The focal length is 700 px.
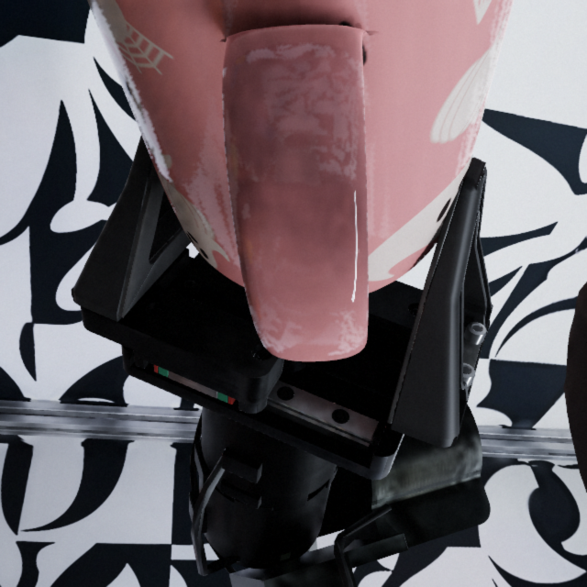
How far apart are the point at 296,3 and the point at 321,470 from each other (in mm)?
201

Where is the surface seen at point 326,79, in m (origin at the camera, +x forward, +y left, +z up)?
(0.085, -0.004, 0.026)

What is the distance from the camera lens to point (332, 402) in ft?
0.79

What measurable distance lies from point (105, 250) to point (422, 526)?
185 millimetres

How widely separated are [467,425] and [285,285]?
0.25m

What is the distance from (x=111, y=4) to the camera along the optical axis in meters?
0.12

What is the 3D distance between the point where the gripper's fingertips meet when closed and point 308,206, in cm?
1.8

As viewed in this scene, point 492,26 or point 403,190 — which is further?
point 403,190

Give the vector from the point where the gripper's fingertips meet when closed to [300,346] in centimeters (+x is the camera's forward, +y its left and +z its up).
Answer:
(2.0, -0.7, -0.2)

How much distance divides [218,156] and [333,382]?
5.09 inches

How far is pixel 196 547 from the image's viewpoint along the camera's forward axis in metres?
0.28

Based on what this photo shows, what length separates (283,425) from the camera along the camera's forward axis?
0.762 feet

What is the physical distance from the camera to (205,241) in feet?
0.59

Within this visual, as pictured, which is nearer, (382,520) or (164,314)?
(164,314)

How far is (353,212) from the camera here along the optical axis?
0.09 meters

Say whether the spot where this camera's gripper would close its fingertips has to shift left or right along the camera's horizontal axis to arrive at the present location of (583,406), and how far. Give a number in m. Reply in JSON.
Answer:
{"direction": "right", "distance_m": 0.038}

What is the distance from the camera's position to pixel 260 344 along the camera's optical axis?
0.23m

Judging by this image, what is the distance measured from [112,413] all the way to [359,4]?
80.5cm

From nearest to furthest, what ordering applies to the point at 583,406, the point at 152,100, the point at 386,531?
the point at 583,406, the point at 152,100, the point at 386,531

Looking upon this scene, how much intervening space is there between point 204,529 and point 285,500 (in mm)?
59

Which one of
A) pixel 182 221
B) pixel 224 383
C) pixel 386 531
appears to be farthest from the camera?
pixel 386 531

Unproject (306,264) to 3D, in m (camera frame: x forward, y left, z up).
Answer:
(0.088, -0.002, 0.004)

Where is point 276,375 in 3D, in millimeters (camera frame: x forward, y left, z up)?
(231, 6, -27)

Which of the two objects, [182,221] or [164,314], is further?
[164,314]

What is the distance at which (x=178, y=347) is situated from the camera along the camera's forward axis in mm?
223

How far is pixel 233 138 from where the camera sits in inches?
3.35

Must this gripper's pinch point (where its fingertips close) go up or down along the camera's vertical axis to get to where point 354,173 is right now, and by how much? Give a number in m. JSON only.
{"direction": "up", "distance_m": 0.020}
